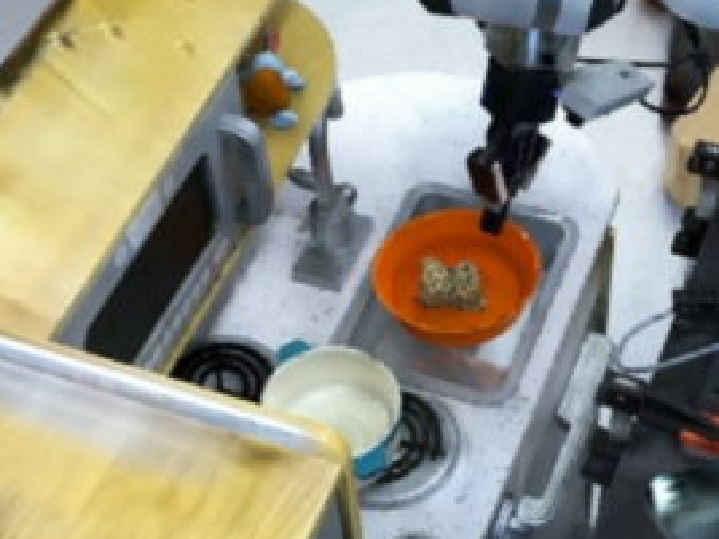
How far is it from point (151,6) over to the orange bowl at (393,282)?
Roughly 0.43 meters
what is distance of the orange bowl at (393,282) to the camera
Roughly 1.56 meters
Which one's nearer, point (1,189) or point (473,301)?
Point (1,189)
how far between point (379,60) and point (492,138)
Roughly 1.18 meters
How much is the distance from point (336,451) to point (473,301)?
Roughly 0.62 meters
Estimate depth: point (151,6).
Roughly 1.24 meters
